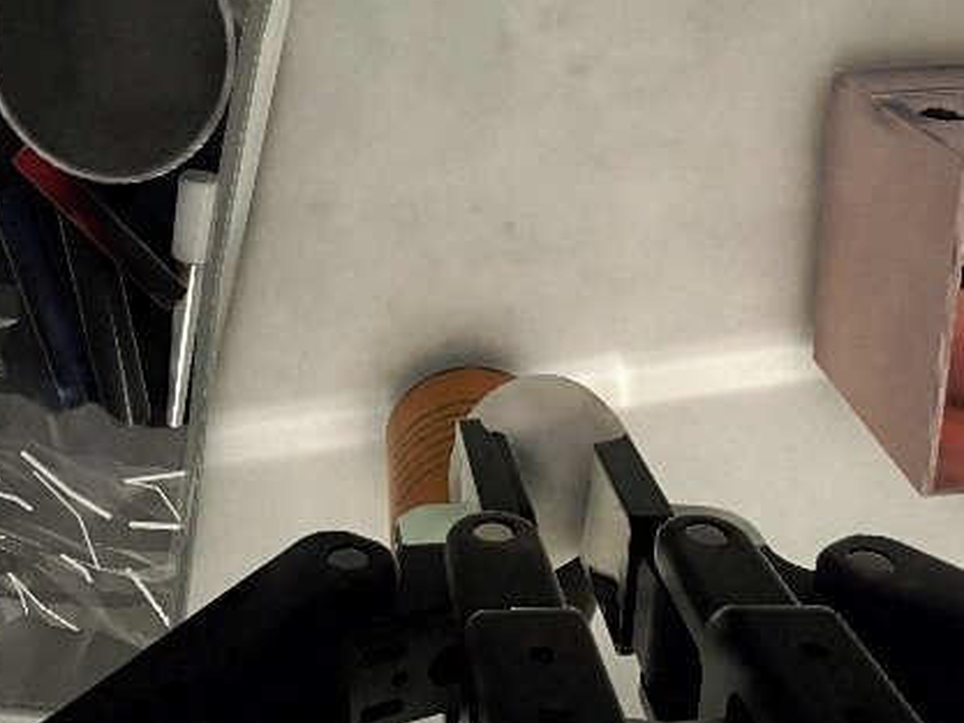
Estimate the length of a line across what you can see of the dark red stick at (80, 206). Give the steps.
Actual span ~ 4.9 cm
Edge pixels: (22, 150), (179, 301)
Span in the image = sqrt((179 - 22)**2 + (301 - 150)**2) = 218 px
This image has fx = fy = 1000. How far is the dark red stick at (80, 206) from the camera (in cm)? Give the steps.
Distance = focal length * actual span / span in the image = 1000 * 4.9 / 218 = 22.5 cm
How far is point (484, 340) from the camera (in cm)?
28.0
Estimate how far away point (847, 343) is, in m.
0.254
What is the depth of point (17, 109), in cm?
21.7
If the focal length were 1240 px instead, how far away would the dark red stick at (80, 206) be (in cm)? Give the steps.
Distance = focal length * actual span / span in the image = 1240 * 4.9 / 218 = 27.9 cm
